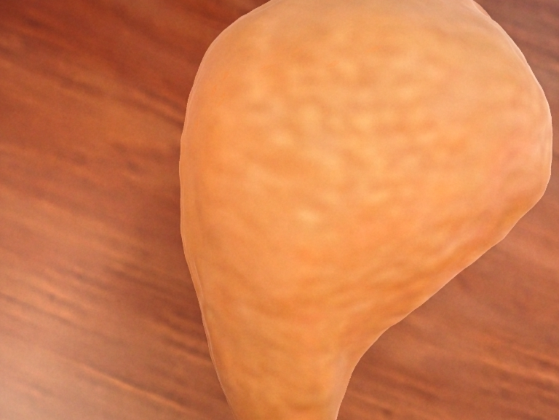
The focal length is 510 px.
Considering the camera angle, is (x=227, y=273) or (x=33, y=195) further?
(x=33, y=195)

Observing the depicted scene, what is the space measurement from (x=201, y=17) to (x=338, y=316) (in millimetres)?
115

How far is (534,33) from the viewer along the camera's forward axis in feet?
0.492

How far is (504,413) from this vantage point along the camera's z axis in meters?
0.134

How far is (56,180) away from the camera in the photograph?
142 millimetres

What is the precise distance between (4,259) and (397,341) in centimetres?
10.9

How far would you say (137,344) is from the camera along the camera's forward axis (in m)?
0.136

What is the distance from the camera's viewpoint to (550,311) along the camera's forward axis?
0.453ft

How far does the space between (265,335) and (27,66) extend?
123mm

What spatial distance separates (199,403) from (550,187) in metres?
0.113

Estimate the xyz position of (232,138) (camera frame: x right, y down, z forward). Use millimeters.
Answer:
(-6, -9, 61)

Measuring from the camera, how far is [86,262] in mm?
139

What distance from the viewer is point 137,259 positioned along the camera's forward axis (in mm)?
139

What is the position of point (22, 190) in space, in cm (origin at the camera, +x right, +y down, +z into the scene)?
(-7.1, -0.5, 14.2)

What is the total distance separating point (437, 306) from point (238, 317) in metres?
0.088

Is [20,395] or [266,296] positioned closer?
[266,296]

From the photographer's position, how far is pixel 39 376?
0.441 feet

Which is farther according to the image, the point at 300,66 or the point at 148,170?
the point at 148,170

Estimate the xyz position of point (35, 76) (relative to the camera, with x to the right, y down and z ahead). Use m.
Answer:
(-0.070, -0.038, 0.147)

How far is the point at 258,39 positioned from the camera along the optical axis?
0.205 feet
